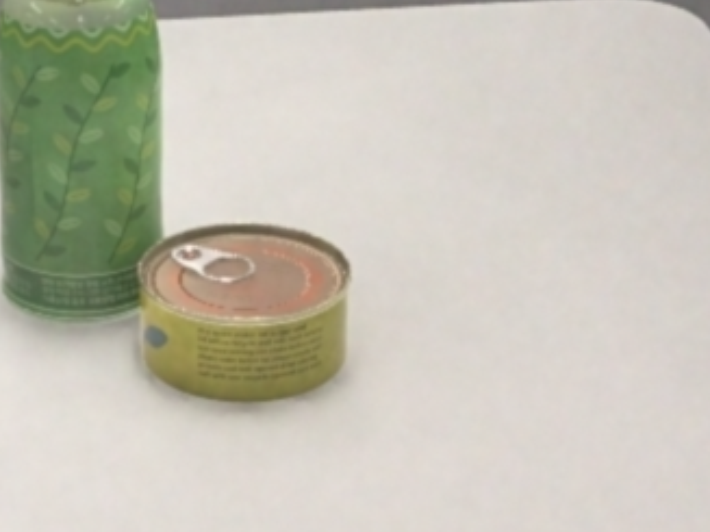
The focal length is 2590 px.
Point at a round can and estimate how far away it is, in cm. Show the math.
Pixel: (263, 296)
Edges: (141, 311), (349, 311)
Size in pixels = 349 − 141 = 208 px
Actual size ≈ 7.2 cm
Distance = focal length × actual size ÷ size in pixels = 2590 × 7.2 ÷ 208 = 89.7 cm
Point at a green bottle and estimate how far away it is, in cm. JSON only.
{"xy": [72, 98], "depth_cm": 89.9}
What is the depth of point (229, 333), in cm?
87.9
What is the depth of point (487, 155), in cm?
107.1
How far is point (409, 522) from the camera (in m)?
0.823
